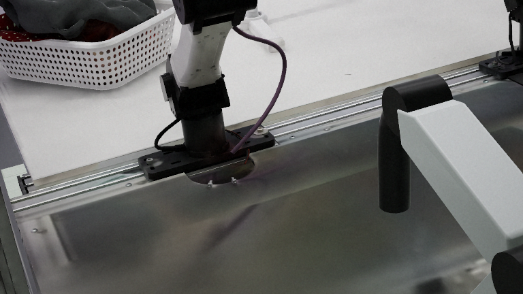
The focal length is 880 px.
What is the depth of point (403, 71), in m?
1.540
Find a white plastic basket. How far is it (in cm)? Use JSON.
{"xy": [146, 26], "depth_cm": 162.0}
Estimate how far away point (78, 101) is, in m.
1.594
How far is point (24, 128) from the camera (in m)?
1.509
